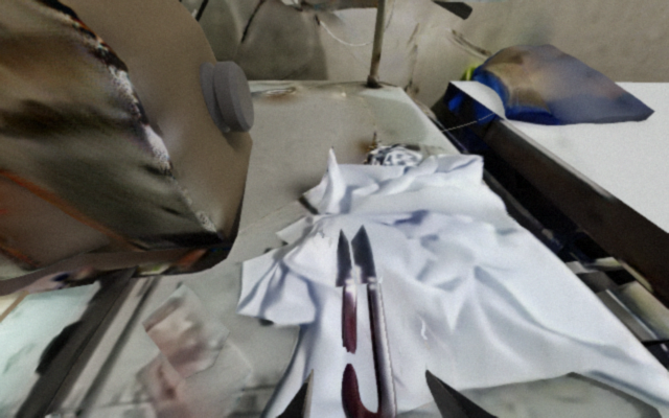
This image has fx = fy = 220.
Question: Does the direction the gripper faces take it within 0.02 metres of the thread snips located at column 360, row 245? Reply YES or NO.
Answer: NO

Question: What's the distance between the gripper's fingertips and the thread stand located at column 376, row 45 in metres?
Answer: About 0.440 metres from the thread stand located at column 376, row 45.

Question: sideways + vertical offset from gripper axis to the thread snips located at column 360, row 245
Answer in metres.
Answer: To center the thread snips located at column 360, row 245 on the tool axis, the gripper moves 0.002 metres to the right and 0.050 metres up.

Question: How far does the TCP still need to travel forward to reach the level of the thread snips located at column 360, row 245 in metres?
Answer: Approximately 0.048 metres.

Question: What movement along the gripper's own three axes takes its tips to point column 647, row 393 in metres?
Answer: Estimate: 0.128 metres to the right, 0.014 metres down and 0.009 metres forward.

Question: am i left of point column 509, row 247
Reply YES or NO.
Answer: YES

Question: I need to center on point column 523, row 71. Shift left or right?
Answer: Right for point column 523, row 71.

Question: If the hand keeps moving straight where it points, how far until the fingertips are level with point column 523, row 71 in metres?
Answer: Close to 0.212 metres.

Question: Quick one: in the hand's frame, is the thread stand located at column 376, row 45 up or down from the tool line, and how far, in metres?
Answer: The up/down move of the end effector in its own frame that lines it up with the thread stand located at column 376, row 45 is 0.360 metres up.

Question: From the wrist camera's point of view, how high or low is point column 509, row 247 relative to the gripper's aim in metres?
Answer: Should be 0.047 metres up.

